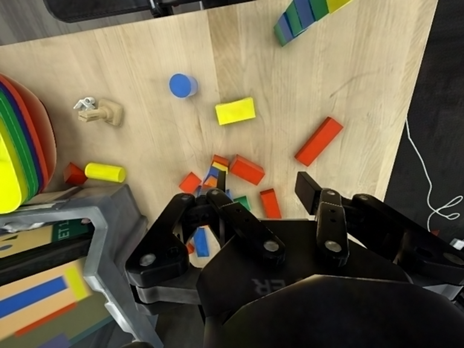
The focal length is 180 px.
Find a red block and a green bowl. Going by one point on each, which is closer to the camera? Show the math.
Red block: pixel (315, 145), depth ~ 33.2 cm
Green bowl: pixel (16, 121), depth ~ 23.3 cm
Compare the depths: 23.3 < 33.2
Answer: green bowl
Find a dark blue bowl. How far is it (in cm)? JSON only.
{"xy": [17, 113], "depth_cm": 23.5}
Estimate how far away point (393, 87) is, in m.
0.30
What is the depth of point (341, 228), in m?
0.09
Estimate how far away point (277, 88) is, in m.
0.30
